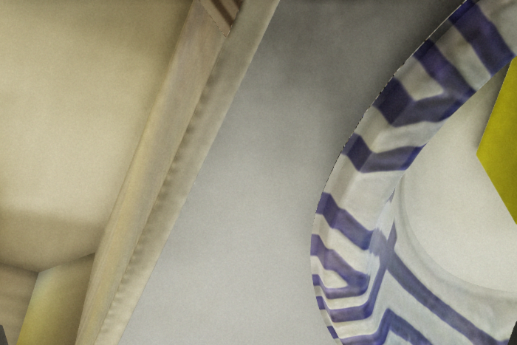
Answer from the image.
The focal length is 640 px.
Euclidean distance to the spot at pixel x=72, y=306 from fingertips (centimetres):
8
the spot at pixel x=436, y=247 distance (gripper tips) (centimetres):
10
